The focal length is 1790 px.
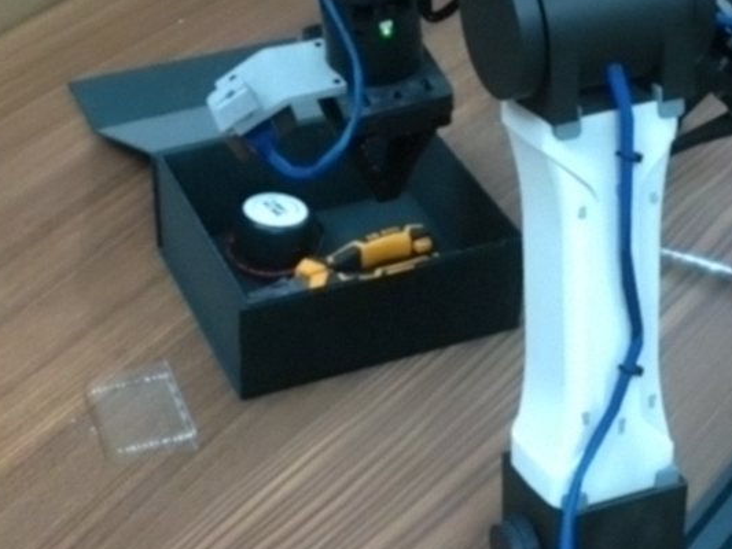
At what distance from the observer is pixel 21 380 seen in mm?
1154

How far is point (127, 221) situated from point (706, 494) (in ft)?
1.549

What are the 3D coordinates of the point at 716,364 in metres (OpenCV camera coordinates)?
(0.230, 0.059, 1.179)

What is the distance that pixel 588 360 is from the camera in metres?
0.795

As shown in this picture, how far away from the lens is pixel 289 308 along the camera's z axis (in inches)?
43.55

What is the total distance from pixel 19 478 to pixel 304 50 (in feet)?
1.019

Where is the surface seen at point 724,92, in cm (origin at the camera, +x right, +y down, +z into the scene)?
(22.8, -11.6, 113.4)

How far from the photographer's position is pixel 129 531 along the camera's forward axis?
1.050 metres

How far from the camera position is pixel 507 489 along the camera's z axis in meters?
0.874

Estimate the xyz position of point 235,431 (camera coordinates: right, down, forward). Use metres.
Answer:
(-0.082, 0.098, 1.119)

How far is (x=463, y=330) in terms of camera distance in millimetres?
1182

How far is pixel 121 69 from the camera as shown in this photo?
4.790 feet

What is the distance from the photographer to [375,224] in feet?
4.237

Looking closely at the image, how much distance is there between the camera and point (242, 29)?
1.515m

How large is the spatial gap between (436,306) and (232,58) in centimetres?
40.3
